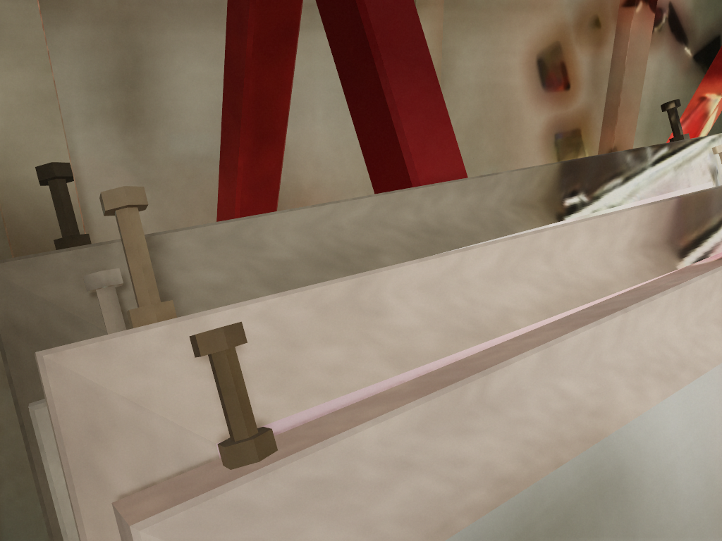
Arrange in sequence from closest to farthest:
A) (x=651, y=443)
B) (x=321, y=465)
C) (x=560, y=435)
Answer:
(x=321, y=465) < (x=560, y=435) < (x=651, y=443)

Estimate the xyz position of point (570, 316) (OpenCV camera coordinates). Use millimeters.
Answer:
(76, 17, 202)

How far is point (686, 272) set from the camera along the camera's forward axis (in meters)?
0.23

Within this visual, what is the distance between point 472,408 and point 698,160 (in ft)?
1.12

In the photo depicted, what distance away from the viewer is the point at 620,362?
177mm

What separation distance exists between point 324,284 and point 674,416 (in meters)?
0.13

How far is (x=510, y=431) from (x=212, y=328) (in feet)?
0.27

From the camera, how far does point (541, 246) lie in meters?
0.21

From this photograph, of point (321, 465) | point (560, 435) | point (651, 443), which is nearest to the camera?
point (321, 465)

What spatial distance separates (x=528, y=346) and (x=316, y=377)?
2.50 inches

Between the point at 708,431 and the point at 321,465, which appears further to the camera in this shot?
the point at 708,431

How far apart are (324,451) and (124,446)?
0.05 metres

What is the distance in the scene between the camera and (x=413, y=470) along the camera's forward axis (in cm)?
13.1

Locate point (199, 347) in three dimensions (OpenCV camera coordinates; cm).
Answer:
(-3.5, 1.7, 12.1)

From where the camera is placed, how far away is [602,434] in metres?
0.17

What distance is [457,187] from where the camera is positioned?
271 mm

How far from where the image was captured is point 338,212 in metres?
0.23

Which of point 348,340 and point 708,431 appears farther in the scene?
point 708,431

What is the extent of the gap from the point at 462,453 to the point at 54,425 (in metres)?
0.10

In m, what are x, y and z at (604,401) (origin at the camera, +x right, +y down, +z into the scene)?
(0.075, 0.040, 0.170)

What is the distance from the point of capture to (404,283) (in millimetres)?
176

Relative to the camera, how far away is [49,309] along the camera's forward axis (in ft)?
0.58

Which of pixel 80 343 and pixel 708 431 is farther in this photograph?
pixel 708 431
